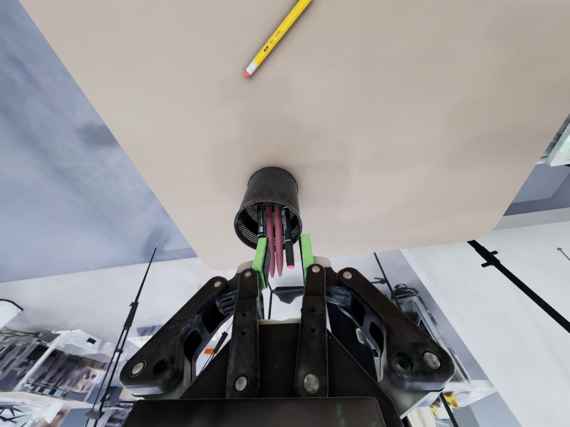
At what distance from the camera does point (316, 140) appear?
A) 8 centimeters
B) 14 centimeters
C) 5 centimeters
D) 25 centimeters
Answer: D
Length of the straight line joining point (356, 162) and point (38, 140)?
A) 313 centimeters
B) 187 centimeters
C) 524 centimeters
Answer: B
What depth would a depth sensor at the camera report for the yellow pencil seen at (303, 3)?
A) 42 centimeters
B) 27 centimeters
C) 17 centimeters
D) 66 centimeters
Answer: C
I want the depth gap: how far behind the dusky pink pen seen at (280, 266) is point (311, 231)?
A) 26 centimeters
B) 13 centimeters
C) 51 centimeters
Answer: B
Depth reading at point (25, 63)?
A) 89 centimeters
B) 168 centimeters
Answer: A
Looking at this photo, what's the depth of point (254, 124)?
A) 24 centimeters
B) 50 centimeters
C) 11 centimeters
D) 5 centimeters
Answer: A
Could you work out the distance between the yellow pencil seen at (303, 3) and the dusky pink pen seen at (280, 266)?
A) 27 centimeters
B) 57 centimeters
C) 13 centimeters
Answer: A
